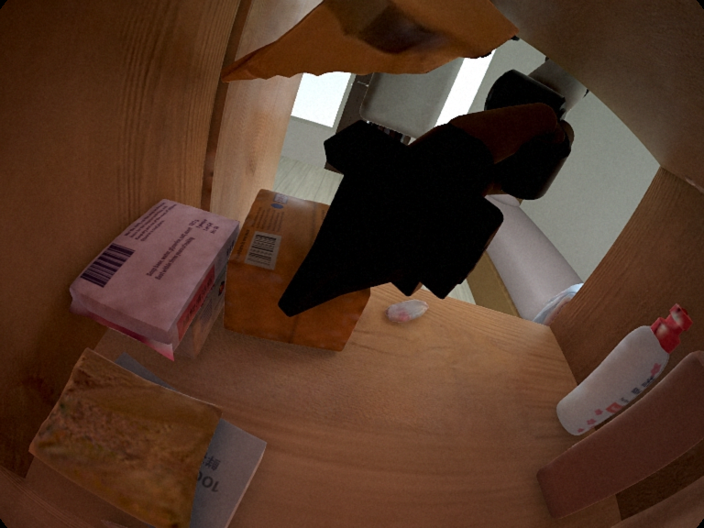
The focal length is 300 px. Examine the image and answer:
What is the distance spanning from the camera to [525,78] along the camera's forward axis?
0.608 feet

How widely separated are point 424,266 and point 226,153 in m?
0.237

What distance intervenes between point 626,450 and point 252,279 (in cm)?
26.5

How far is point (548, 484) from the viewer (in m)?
0.150

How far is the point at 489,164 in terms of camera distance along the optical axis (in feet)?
0.522

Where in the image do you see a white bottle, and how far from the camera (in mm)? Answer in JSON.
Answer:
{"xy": [626, 382], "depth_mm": 163}

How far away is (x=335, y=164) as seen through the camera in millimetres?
165

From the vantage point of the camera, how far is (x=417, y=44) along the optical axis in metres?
0.130

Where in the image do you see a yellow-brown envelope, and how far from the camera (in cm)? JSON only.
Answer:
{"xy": [344, 41], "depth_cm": 14.0}

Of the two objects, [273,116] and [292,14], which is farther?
[273,116]

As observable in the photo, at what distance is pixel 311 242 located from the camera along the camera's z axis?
20.0 cm

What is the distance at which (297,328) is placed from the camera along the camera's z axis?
19.4 centimetres

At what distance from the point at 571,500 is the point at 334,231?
0.251 meters

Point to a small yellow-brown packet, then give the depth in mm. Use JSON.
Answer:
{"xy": [148, 474], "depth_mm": 71}

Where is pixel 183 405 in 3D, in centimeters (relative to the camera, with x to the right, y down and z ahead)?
(-6.9, 5.8, 10.0)

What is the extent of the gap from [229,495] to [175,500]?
26 mm

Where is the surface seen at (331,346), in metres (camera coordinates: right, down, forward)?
(-0.015, 0.059, 0.209)

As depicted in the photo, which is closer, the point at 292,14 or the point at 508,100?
the point at 508,100

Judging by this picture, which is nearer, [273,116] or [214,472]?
[214,472]

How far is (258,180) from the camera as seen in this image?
531 mm

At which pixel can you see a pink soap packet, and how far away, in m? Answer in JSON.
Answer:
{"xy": [126, 289], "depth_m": 0.121}
